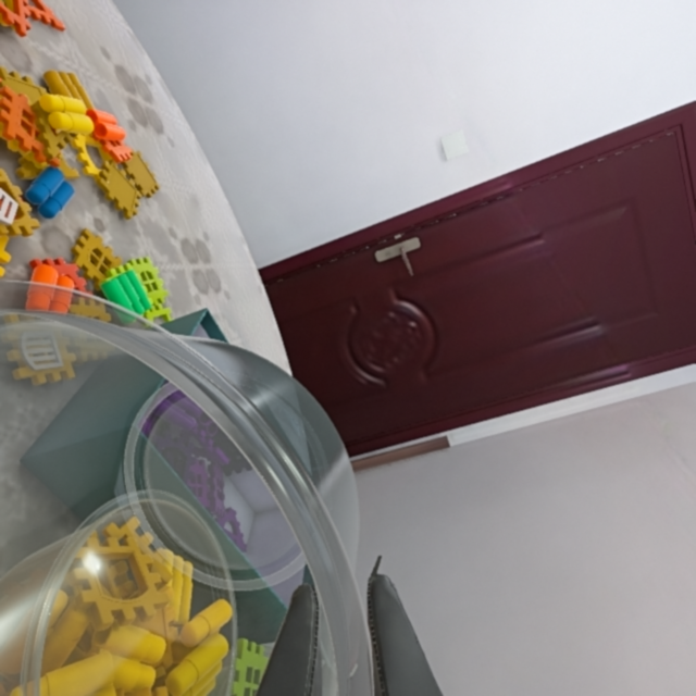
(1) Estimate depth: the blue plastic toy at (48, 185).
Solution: 1.4 ft
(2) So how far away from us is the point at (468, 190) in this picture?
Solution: 6.2 ft
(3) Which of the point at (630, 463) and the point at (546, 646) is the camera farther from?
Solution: the point at (630, 463)
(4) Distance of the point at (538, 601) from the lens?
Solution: 4.3 ft
